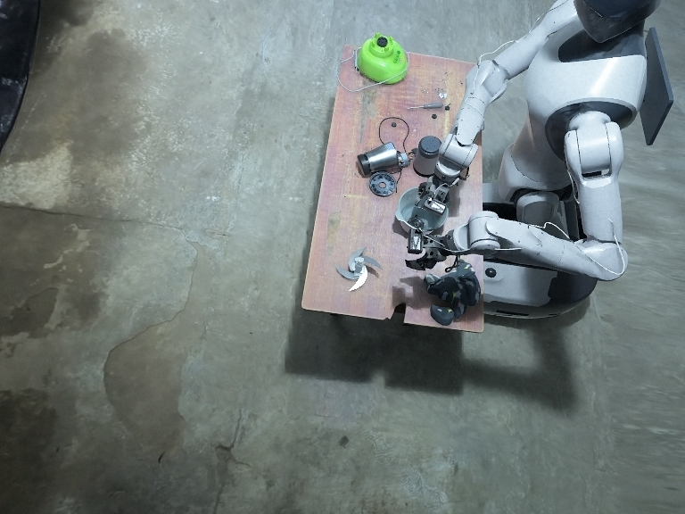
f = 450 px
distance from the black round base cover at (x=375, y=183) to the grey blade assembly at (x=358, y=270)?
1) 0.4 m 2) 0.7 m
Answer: 1
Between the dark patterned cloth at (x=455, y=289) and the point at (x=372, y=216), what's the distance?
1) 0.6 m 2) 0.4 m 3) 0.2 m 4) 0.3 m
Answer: 2
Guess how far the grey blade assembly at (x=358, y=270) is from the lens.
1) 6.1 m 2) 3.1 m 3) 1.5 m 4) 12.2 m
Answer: 3
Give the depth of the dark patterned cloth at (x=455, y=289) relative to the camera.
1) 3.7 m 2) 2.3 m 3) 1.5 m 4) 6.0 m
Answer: 3
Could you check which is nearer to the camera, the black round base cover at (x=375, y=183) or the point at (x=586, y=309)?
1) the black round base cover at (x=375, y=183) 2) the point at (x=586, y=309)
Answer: 1
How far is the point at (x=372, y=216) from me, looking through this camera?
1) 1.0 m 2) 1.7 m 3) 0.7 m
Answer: 2
